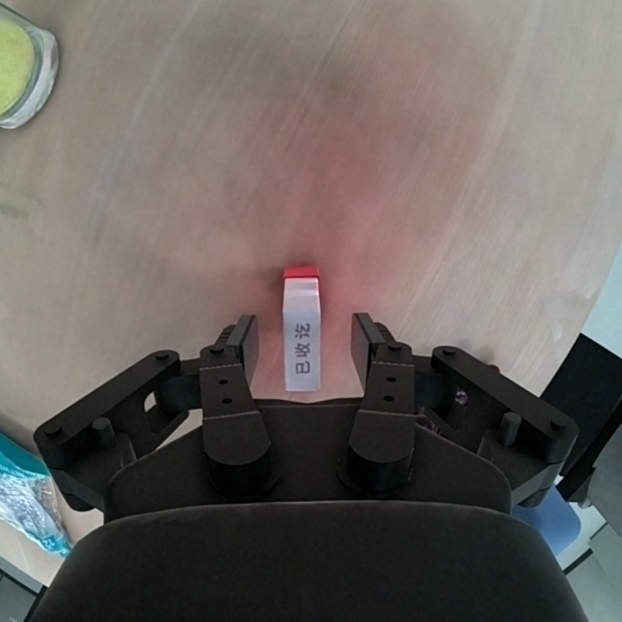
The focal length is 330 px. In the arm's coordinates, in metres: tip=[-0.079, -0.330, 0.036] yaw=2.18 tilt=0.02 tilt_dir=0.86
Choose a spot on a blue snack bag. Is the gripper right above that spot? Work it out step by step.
Blue snack bag: pixel (19, 489)
Going straight down, the gripper lands at: (304, 325)
Offset right in the image: about -0.287 m
Offset up in the image: about -0.191 m
Image right, in the arm's axes = (cos(yaw), sin(yaw)) = (cos(2.18), sin(2.18)) = (-0.572, 0.820)
Image up, in the arm's axes = (-sin(yaw), cos(yaw)) = (-0.820, -0.572)
Move = offset right * image right + offset up * image up = -0.287 * (-0.572, 0.820) + (-0.191) * (-0.820, -0.572) = (0.321, -0.126) m
Goal = tip + move = (-0.079, -0.330) + (0.321, -0.126) = (0.242, -0.456) m
Length of the move = sqrt(0.321^2 + (-0.126)^2) = 0.345 m
Lined up (within 0.02 m)? 0.345 >= 0.02, so no
